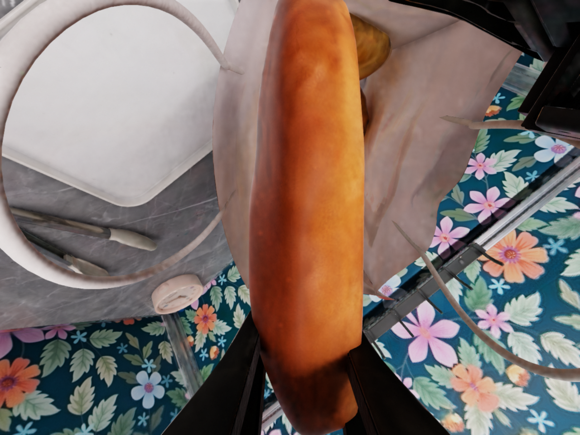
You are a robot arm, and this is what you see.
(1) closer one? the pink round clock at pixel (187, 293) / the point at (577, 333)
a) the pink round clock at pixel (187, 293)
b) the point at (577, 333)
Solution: b
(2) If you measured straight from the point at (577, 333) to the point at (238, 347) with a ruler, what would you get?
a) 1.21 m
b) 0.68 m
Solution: b
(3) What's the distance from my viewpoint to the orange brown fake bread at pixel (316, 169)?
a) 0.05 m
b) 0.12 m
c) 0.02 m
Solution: a
